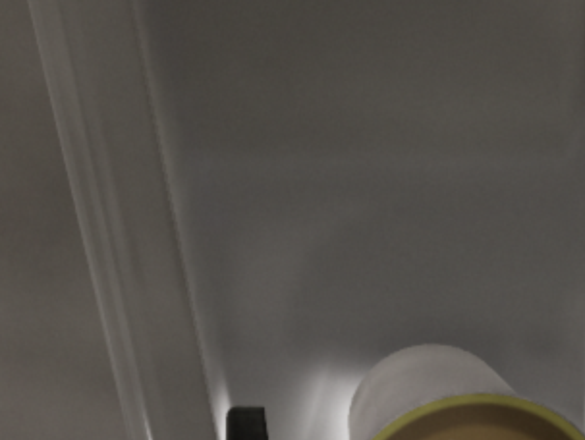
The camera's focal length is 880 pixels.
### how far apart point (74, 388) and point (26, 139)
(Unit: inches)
about 2.2 in

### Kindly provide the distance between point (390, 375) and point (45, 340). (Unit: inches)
about 3.1 in

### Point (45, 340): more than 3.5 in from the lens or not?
yes

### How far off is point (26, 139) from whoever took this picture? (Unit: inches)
about 7.4 in

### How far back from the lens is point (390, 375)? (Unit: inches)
about 7.1 in

